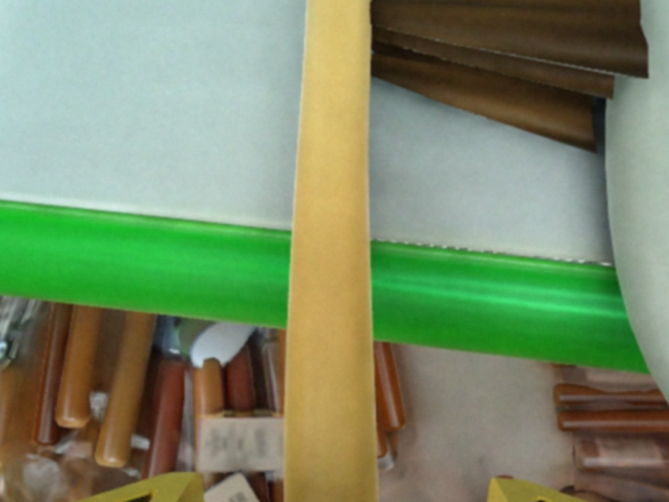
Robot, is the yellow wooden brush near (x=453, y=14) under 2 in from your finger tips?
nope
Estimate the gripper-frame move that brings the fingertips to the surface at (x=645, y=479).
8.7 in right, 10.1 in down, 10.9 in forward
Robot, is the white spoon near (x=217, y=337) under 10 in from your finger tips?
nope
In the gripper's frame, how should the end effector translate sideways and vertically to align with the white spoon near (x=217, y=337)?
3.9 in left, 6.6 in down
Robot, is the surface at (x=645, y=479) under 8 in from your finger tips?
nope
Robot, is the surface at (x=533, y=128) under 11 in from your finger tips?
yep
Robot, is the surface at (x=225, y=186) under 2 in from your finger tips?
nope
